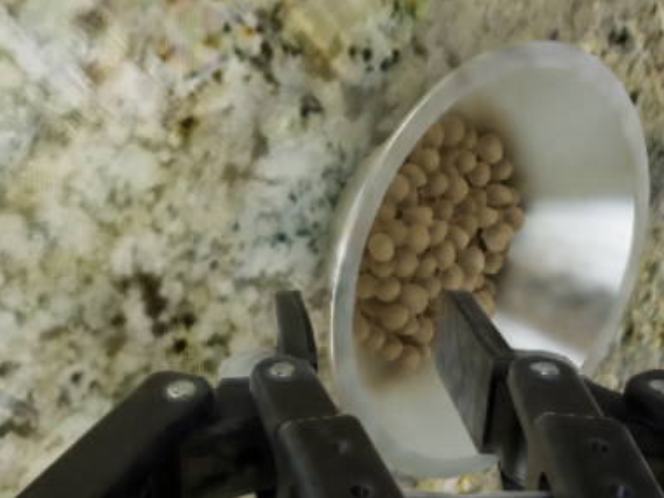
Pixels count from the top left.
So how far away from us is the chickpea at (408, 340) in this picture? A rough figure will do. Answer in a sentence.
It's about 25 centimetres away.
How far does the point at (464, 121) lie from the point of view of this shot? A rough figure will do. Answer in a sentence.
It's about 24 centimetres away.
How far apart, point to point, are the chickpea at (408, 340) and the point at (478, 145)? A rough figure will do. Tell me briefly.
Straight line: 7 centimetres.
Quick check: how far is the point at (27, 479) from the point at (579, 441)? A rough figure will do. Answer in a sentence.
I'd say 16 centimetres.
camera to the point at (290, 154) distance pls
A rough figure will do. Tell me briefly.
About 22 centimetres from the camera.
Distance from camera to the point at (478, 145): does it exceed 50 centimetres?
No.
